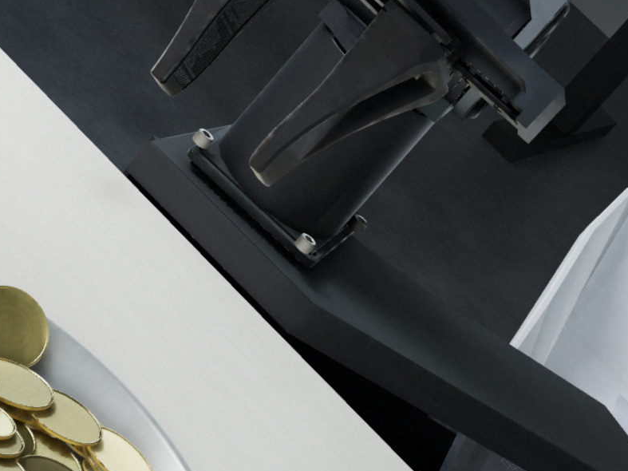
**What is the distance between the camera and point (300, 310)? Measure in cm. No need to be exact.**
113 cm

**From the camera, how far is point (21, 278)? Measure in cm. No need to be exact.**
100 cm

**I want to know how far point (1, 153) is from the camera. Measure in cm. No need to be exact.**
107 cm

**Find the distance between point (361, 156) and the camera. Measure in cm. No need to be exact.**
113 cm

**Has point (527, 14) got more than 47 cm of space between it and the camera? Reply YES or NO.**
YES

**Point (353, 160) vs point (373, 70): is the first one nearer the camera? Reply YES or NO.**
NO

